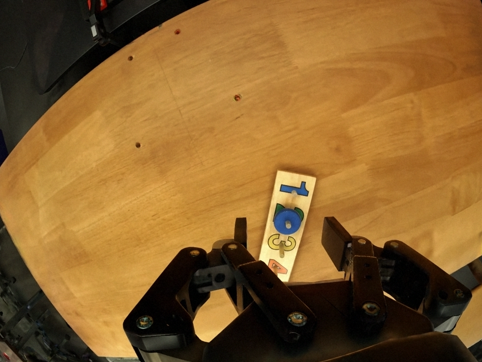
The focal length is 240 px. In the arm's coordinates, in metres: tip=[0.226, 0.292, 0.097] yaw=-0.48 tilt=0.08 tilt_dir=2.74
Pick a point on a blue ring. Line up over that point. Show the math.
Blue ring: pixel (294, 216)
Where the gripper would land: (274, 173)
Gap right in the image: about 0.029 m
Gap up in the image: about -0.053 m
Image right, in the arm's axes = (cos(yaw), sin(yaw)) = (cos(-0.48), sin(-0.48)) = (0.887, -0.462)
Image up, in the arm's axes = (-sin(yaw), cos(yaw)) = (0.462, 0.887)
Move = gap right * image right + gap up * image up = 0.029 * (0.887, -0.462) + (-0.053) * (0.462, 0.887) = (0.001, -0.060) m
New position = tip + move = (0.226, 0.292) + (0.001, -0.060) = (0.227, 0.232) m
Length of the move = sqrt(0.001^2 + (-0.060)^2) = 0.060 m
Lined up before the move (within 0.02 m)? 0.060 >= 0.02, so no
